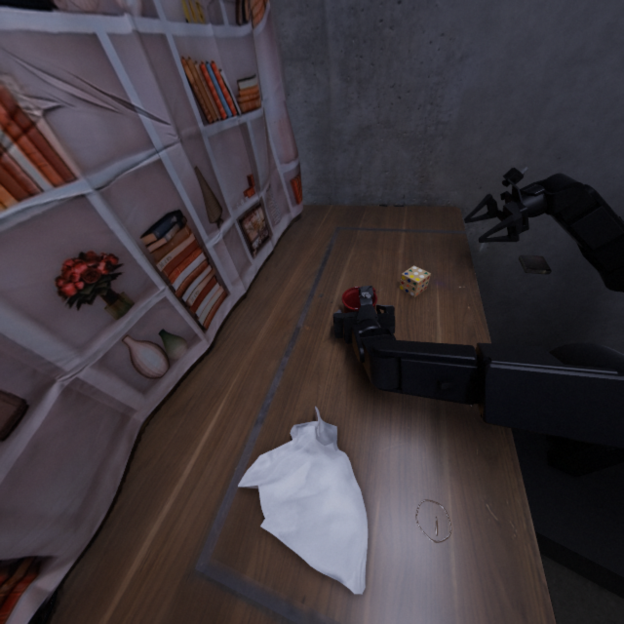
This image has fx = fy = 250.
Relative to the camera, the spot at pixel (x=149, y=164) sits at a depth of 18 inches.
The distance between the camera and the cube @ (x=413, y=284) comes out to 27 inches.
Seen from the camera, the spot at pixel (x=474, y=108) lies at a depth of 33 inches.
Of the spot at pixel (x=186, y=263) and the crumpled sheet @ (x=291, y=481), nearest the camera position is the crumpled sheet @ (x=291, y=481).
In this image, the depth of the spot at pixel (x=546, y=318) is roughly 51 inches.
Straight-line distance, the cube @ (x=413, y=284) to the spot at pixel (x=474, y=108): 27 inches.
